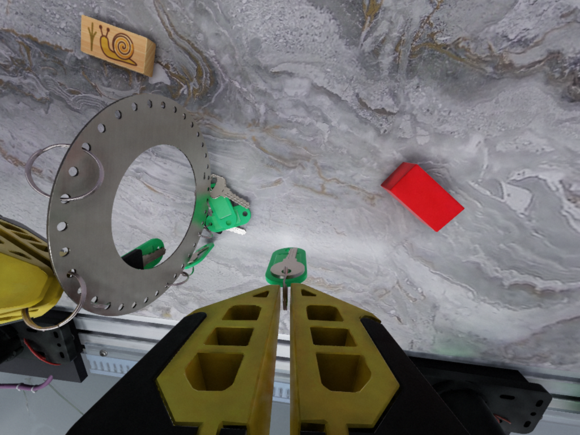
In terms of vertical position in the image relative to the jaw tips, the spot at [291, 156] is further up.
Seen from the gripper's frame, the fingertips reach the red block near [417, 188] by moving 109 millimetres to the right, 12 millimetres up and 111 millimetres forward.
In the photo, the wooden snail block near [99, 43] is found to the left of the gripper.
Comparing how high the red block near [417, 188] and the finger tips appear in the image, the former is higher.
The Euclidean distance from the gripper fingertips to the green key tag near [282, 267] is 19 millimetres.
